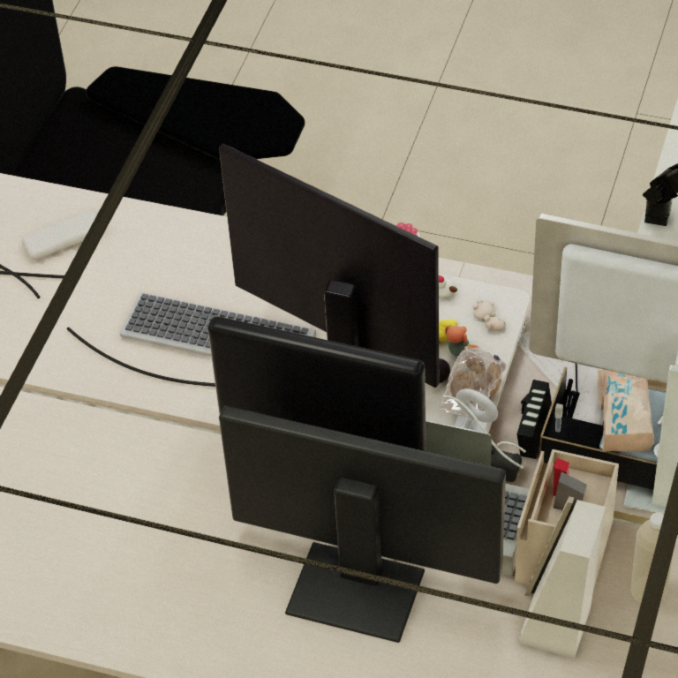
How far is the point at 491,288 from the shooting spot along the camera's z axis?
4559 millimetres

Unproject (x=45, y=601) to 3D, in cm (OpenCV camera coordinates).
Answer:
(-59.0, 52.8, 412.9)

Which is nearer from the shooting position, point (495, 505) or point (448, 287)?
point (495, 505)

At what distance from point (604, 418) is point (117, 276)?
1.202 metres

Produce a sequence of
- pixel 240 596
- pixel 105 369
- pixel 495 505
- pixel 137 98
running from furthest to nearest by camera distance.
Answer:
1. pixel 137 98
2. pixel 105 369
3. pixel 240 596
4. pixel 495 505

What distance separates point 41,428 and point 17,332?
0.946 ft

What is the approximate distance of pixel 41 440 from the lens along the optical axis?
173.17 inches

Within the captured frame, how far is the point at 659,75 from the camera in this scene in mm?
6164

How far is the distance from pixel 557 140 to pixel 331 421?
2207mm

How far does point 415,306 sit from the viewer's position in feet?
13.259

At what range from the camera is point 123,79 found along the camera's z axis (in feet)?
18.182

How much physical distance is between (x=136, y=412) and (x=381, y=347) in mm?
601

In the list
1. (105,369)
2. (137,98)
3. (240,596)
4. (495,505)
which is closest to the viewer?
(495,505)

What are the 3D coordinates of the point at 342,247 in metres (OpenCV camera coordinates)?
(0.006, -0.181, 4.059)

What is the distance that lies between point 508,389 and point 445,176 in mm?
1596

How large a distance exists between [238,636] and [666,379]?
98.7cm

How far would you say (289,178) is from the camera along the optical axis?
4021 millimetres

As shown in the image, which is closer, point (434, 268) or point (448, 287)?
point (434, 268)

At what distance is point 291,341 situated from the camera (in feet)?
12.775

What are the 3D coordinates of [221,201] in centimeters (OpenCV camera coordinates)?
(-30.5, -35.5, 531.4)

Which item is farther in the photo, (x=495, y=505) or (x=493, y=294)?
(x=493, y=294)

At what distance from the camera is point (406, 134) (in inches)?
237.86

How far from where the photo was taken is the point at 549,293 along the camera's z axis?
4.038 metres
